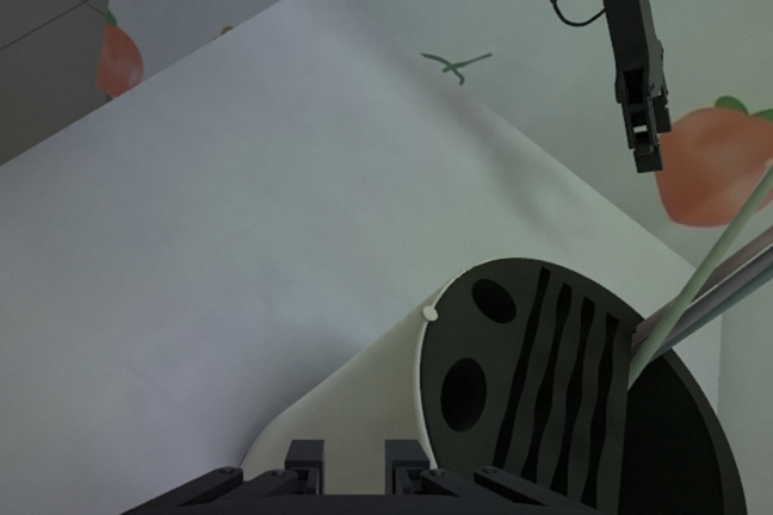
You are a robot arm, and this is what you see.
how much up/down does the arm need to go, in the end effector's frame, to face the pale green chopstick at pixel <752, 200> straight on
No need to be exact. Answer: 8 centimeters up
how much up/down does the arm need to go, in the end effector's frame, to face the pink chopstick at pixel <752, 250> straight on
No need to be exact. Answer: 6 centimeters up
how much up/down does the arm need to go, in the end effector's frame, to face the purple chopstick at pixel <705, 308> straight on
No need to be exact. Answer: 4 centimeters up
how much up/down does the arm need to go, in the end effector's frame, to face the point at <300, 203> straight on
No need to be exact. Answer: 12 centimeters up
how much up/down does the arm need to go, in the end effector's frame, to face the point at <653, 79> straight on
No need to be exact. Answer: 21 centimeters up
